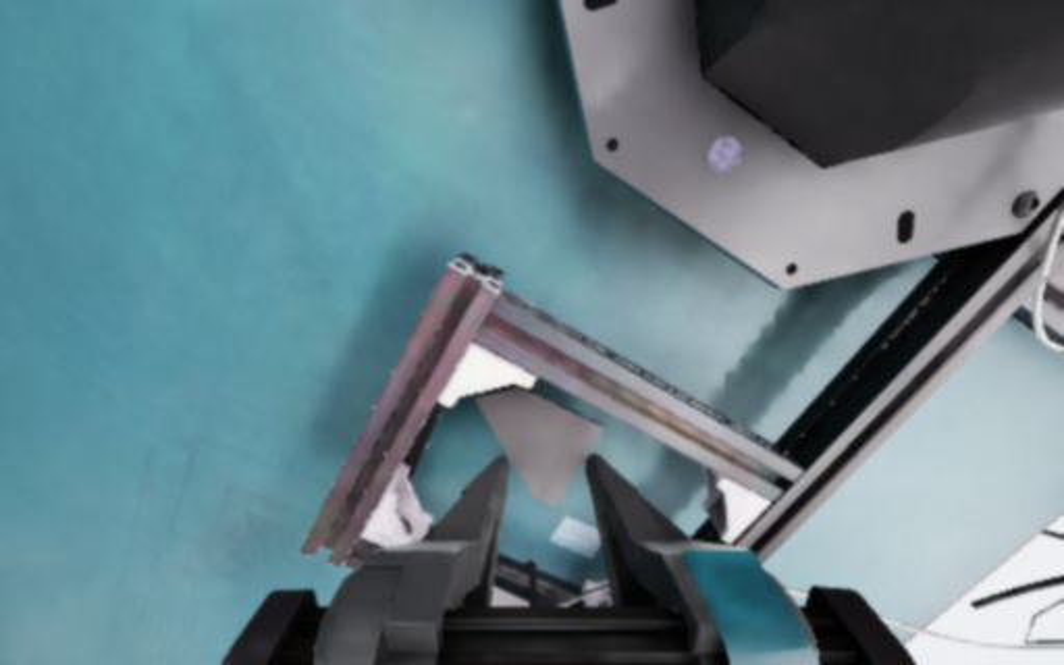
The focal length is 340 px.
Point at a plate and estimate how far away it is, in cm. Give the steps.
Location: (545, 464)
Opposite edges: (480, 408), (579, 467)
Size in the image = √((579 − 480)² + (467 − 408)²) = 115 px
Physical size ≈ 5.5 cm
Distance = focal length × physical size / size in the image = 340 × 5.5 / 115 = 16.3 cm
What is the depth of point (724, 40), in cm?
9.4
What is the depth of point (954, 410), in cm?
18.5
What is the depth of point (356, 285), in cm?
16.2
